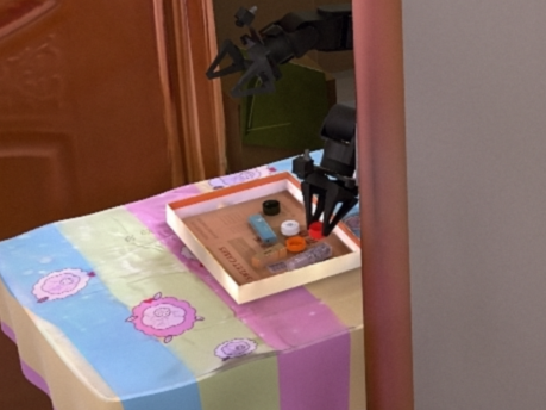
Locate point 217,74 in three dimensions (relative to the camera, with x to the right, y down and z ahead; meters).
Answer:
(-0.103, -0.240, 3.379)

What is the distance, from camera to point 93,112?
335.3cm

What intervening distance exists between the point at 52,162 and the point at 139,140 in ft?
0.570

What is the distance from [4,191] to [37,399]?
1.549 ft

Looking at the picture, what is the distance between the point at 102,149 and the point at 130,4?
0.285 m

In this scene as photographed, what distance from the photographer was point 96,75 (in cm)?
332.3

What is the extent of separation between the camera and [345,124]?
2890 mm

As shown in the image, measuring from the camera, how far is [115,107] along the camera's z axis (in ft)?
11.059

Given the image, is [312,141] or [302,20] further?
[312,141]

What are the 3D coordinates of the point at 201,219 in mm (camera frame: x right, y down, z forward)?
(-121, 25, 3104)

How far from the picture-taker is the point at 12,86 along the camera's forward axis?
325.5 cm

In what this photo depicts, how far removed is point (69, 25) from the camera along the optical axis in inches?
128.11

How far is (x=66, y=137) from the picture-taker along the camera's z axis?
335.2 centimetres

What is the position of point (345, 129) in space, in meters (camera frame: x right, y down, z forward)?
(0.114, -0.119, 2.890)

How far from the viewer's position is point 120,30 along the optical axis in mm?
3305

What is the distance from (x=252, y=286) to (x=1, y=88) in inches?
26.74

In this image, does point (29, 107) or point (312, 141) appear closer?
point (29, 107)

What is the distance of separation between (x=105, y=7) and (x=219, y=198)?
0.422 metres

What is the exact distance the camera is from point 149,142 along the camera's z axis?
3436 mm

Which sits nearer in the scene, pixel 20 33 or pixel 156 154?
pixel 20 33

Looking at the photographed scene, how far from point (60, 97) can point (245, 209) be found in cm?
43.3
